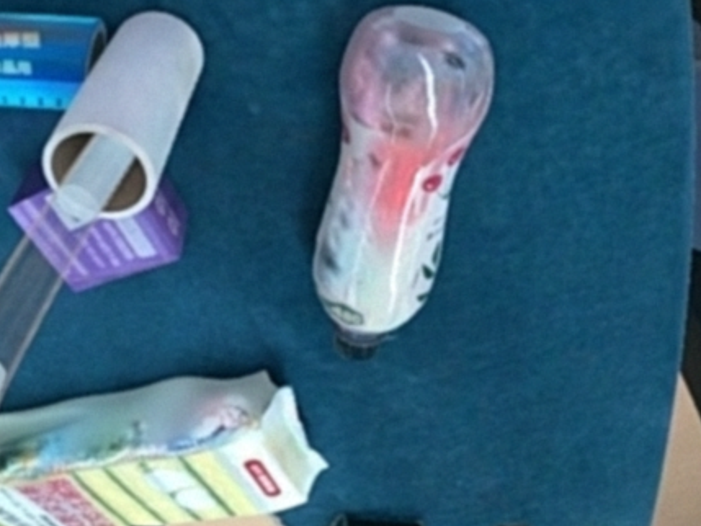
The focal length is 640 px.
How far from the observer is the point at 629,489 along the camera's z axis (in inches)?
25.70

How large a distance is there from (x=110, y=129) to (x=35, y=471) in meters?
0.32

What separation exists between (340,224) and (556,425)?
338 millimetres

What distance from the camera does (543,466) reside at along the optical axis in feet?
1.96

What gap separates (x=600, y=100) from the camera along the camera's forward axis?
33.7 centimetres

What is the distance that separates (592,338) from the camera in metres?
0.47

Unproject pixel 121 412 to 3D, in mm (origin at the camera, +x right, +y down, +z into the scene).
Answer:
(-166, 105, 435)

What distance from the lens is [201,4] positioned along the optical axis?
0.942 feet

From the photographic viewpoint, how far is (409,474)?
58.4 centimetres

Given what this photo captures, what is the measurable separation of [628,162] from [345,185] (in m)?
0.18

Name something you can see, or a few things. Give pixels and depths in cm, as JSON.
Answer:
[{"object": "clear test tube", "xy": [69, 219], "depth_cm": 21.3}, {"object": "white cardboard tube", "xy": [146, 95], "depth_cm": 23.8}, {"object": "plastic bottle", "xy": [407, 102], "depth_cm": 26.2}, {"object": "yellow package", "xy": [15, 490], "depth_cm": 43.1}]

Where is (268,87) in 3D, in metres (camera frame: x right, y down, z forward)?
(-0.041, -0.091, 0.321)

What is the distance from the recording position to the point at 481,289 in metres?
0.43

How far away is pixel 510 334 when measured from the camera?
0.46 meters
